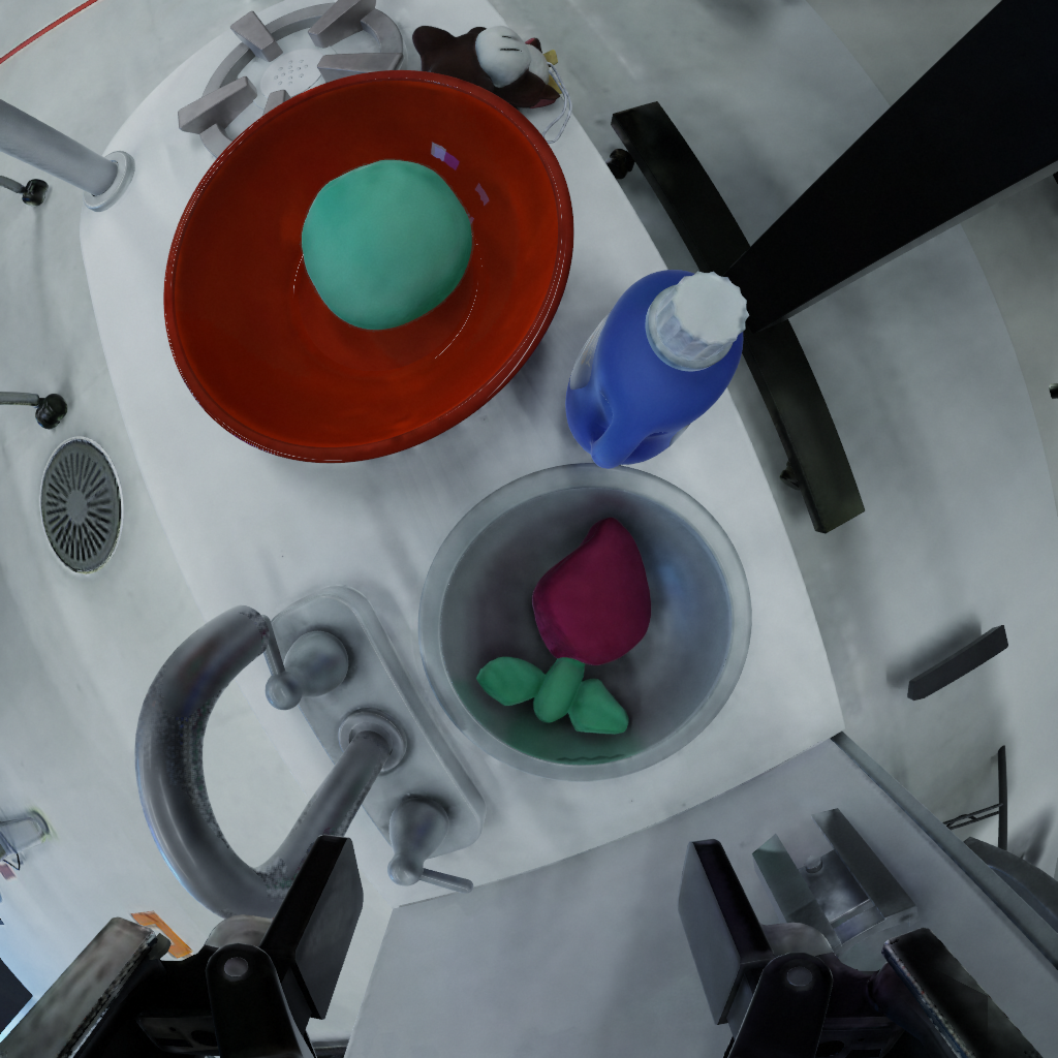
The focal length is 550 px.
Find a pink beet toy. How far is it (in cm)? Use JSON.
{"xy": [598, 630], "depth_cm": 27.3}
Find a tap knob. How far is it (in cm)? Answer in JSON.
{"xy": [307, 661], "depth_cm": 21.6}
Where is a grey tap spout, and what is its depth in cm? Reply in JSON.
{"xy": [189, 859], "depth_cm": 10.0}
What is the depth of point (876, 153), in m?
0.249
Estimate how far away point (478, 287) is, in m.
0.214
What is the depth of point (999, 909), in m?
0.109
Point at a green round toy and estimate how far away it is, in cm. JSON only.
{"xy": [402, 212], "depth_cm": 15.7}
